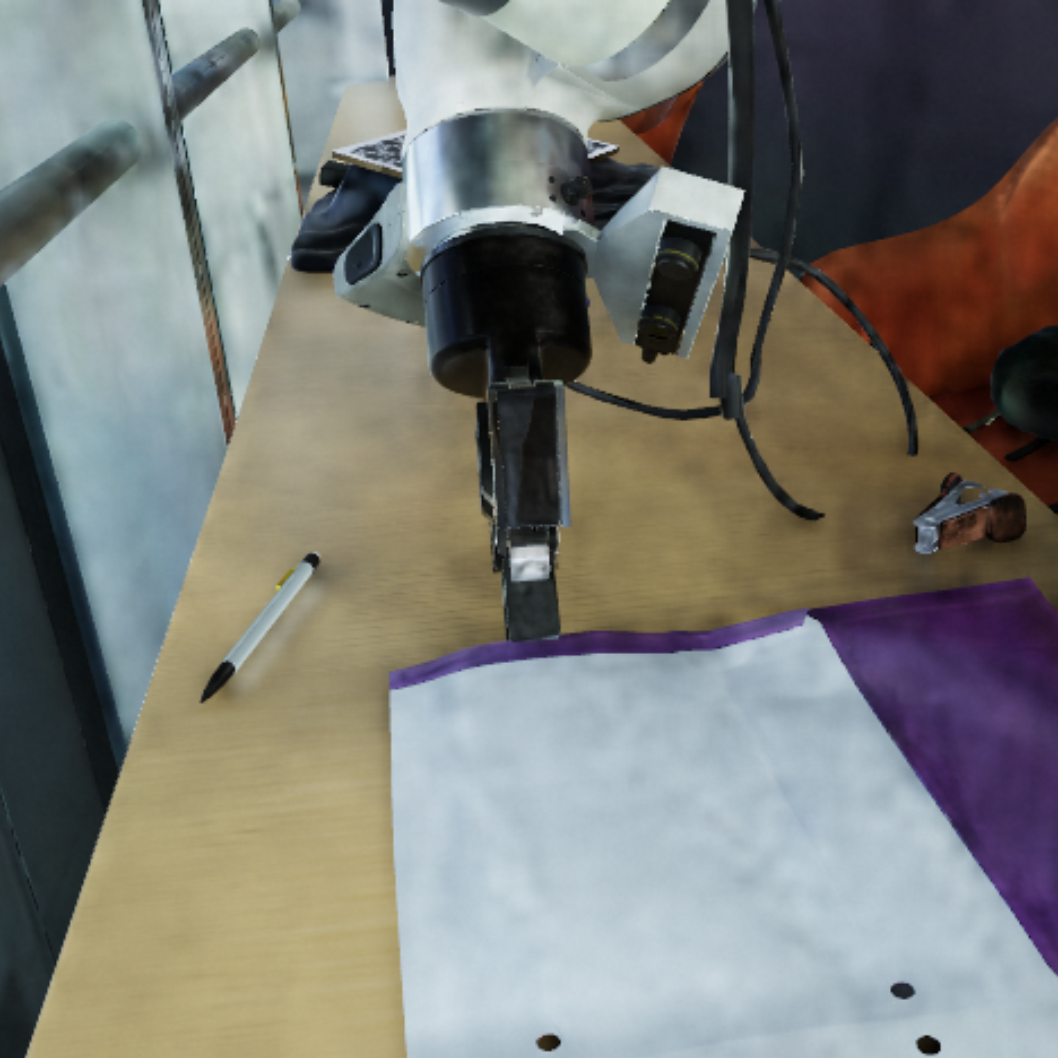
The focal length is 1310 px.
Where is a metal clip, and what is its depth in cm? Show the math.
Position in the image: (1004, 527)
Endpoints: (918, 516), (1023, 501)
Size in pixels = √((1023 - 918)² + (516 - 501)²) = 106 px
Physical size ≈ 5.2 cm
Distance from the camera = focal length · physical size / size in pixels = 1310 · 5.2 / 106 = 64.3 cm
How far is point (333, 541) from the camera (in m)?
0.730
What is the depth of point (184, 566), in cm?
124.1
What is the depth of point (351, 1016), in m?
0.410
